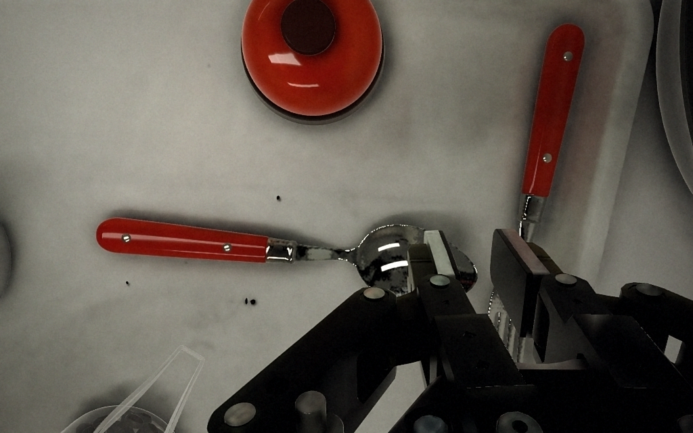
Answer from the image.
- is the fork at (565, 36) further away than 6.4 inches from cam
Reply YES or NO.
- YES
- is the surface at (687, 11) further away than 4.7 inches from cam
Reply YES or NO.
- YES
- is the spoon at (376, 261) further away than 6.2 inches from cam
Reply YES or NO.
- YES
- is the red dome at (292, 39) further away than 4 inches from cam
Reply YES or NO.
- YES
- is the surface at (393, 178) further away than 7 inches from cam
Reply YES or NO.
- YES
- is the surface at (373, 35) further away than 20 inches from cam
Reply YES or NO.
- NO
